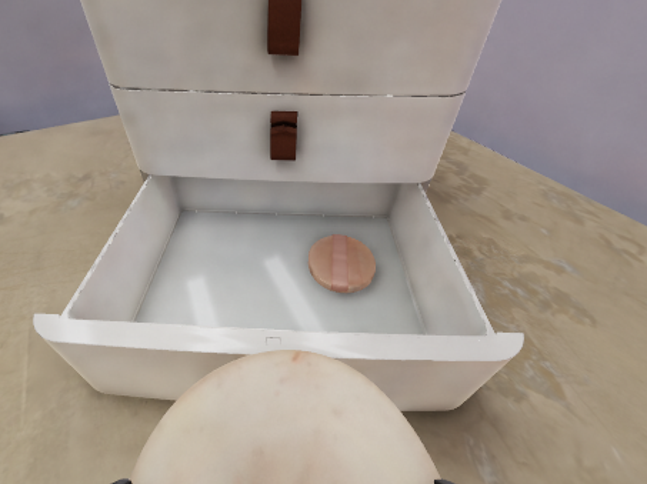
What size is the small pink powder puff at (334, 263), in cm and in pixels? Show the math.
Physical size ≈ 5.9 cm
Opposite edges: (308, 263), (375, 263)
Apparent size = 375 - 308 = 67 px
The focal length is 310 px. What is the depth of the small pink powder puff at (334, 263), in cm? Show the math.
Depth = focal length * physical size / apparent size = 310 * 5.9 / 67 = 27.3 cm
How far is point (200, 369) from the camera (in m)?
0.17
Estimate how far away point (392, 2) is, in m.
0.18
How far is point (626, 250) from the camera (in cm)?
31.4
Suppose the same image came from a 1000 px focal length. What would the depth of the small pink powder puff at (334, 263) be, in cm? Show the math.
Depth = focal length * physical size / apparent size = 1000 * 5.9 / 67 = 88.1 cm
